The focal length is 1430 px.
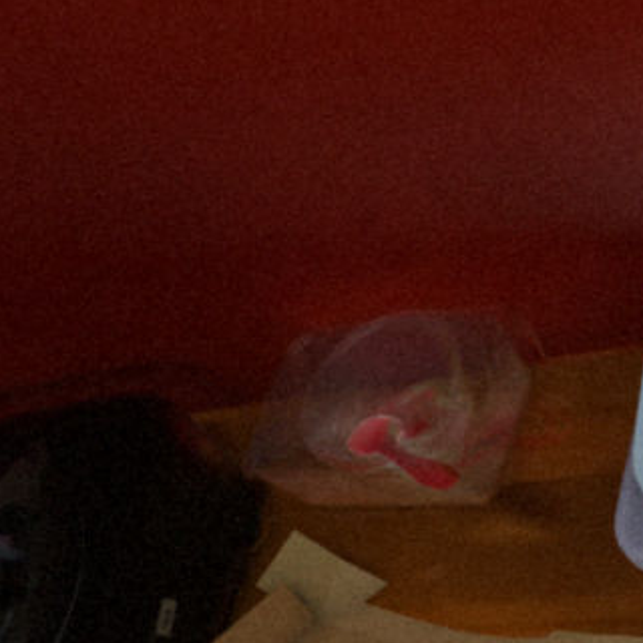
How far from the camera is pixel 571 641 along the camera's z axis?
0.746 m

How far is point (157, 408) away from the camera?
0.910 metres

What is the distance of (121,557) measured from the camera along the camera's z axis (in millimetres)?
847

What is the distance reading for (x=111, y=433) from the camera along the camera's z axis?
914 millimetres

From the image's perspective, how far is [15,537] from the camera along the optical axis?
0.930 m

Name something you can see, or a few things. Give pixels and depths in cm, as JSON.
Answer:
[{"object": "red plastic spoon", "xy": [378, 441], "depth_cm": 82.0}]
